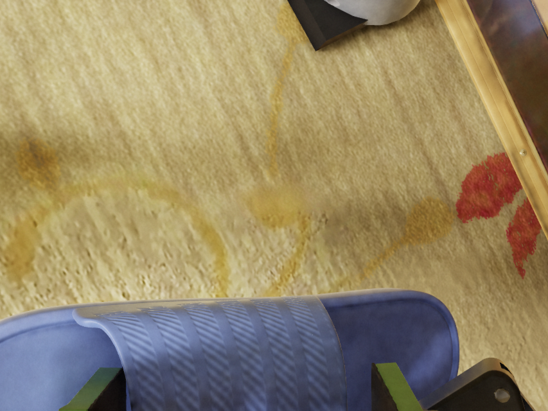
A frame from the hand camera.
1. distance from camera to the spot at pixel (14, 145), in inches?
14.3 in, roughly.
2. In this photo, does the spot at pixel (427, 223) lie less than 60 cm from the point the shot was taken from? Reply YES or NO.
YES.
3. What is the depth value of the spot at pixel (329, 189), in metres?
0.446 m from the camera.
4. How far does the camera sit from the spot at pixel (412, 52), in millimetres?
It's roughly 492 mm from the lens.
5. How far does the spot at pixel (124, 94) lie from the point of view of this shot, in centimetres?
Roughly 39.5 cm.
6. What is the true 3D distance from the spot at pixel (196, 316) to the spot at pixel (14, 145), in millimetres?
Straight line: 268 mm.
